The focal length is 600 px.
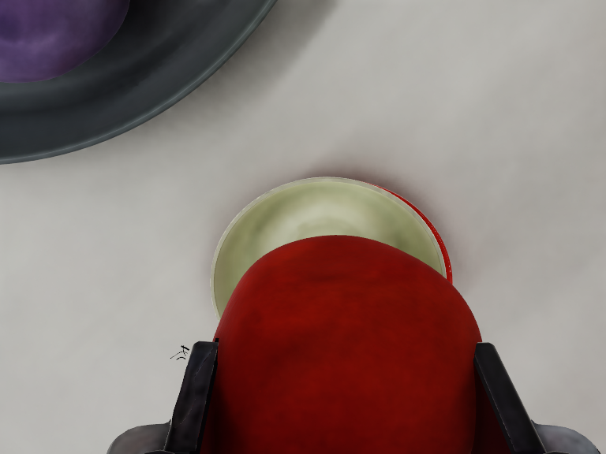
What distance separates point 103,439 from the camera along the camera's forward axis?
0.939 feet

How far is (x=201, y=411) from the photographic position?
12.3 centimetres

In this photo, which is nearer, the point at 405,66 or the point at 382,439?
the point at 382,439

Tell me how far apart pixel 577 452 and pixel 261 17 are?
0.447 ft

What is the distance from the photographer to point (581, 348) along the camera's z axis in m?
0.266

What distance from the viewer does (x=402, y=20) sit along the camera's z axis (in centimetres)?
21.0

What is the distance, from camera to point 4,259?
24.7 cm

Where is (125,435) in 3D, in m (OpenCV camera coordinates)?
(-0.036, 0.042, 0.121)

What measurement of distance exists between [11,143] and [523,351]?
0.729 ft

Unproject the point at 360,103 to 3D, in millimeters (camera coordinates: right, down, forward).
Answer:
(21, -46, 221)

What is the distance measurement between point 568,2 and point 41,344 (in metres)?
0.251

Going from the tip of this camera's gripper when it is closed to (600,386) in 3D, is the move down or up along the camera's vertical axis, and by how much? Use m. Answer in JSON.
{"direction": "down", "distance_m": 0.039}

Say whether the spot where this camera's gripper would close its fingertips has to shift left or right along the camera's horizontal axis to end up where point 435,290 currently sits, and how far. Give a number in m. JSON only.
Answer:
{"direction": "right", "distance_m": 0.021}

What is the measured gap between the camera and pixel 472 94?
0.220m

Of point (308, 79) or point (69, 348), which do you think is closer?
point (308, 79)

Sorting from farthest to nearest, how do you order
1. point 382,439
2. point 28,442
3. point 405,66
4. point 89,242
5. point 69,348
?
point 28,442 → point 69,348 → point 89,242 → point 405,66 → point 382,439

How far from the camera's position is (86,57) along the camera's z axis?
17.2 centimetres

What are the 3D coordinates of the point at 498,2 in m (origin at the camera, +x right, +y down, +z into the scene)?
(0.068, -0.078, 0.207)

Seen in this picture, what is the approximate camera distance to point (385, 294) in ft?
0.433

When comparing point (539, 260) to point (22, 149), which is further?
point (539, 260)

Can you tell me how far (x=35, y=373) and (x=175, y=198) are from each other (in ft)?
0.363

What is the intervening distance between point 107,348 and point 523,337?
184 mm

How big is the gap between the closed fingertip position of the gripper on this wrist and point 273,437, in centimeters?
3.9

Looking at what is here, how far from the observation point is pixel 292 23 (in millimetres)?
210

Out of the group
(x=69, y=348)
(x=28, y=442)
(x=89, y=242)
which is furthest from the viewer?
(x=28, y=442)

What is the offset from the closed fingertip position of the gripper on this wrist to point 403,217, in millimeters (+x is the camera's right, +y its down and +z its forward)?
(26, -38, 58)

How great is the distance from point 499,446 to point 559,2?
0.518 ft
